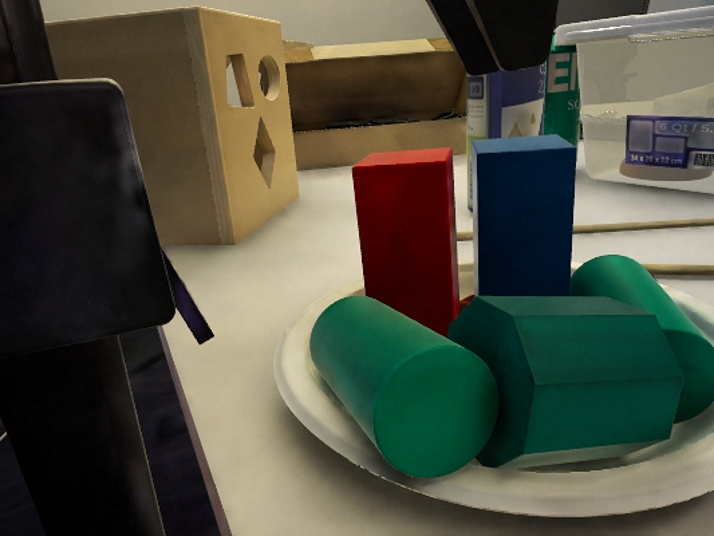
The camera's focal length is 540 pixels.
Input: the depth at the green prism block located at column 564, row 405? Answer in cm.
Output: Roughly 11.0 cm.
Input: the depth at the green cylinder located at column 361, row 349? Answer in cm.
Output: Roughly 12.8 cm.
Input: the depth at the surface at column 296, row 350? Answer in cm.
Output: Roughly 17.5 cm.
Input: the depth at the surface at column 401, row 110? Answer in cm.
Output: Roughly 72.2 cm.
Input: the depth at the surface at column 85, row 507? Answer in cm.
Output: Roughly 9.9 cm.
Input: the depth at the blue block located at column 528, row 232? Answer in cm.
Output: Roughly 17.3 cm.
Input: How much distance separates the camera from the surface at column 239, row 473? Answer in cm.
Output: The depth is 14.8 cm.
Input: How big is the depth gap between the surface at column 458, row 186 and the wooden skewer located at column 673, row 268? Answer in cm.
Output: That's about 22.2 cm.
